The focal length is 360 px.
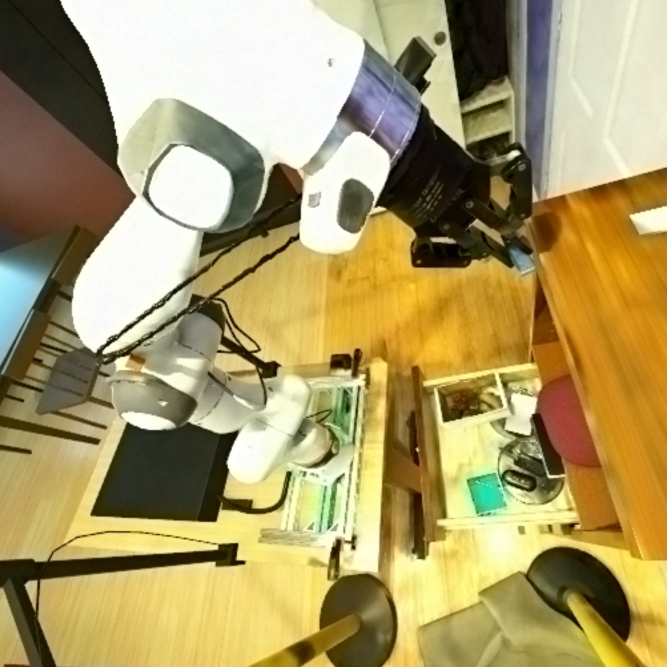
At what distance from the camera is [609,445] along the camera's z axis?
259 mm

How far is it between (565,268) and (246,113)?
0.326 meters

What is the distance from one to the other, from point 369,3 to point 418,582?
2609mm

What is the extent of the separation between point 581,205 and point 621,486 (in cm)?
29.8

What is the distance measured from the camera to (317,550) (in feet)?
3.431

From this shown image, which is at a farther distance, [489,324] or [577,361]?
[489,324]

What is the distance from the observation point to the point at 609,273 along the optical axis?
0.319 metres

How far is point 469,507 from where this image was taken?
710mm

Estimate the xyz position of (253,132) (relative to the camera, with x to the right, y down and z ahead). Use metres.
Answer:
(-0.044, -0.120, 0.223)

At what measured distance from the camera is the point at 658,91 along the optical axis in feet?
2.401

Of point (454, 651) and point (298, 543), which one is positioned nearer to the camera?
point (298, 543)

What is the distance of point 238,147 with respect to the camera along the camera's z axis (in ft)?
0.739

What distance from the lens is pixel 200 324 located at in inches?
23.40

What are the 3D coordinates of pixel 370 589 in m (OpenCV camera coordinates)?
(0.187, 1.120, 1.554)

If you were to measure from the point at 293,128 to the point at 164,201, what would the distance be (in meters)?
0.106

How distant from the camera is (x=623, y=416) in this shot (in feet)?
0.862

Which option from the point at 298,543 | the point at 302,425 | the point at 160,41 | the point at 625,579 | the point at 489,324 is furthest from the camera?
the point at 489,324
